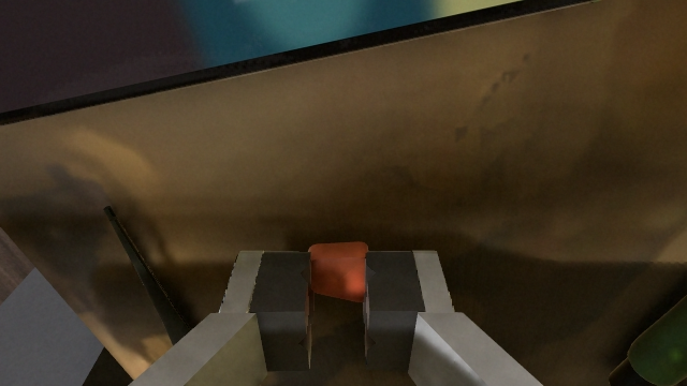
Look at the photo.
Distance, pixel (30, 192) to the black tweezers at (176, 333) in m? Roughly 0.049 m.
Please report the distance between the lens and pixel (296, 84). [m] Roughly 0.074 m.
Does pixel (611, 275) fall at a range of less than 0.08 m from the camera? No.
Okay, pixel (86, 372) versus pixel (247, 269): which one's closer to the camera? Pixel (247, 269).
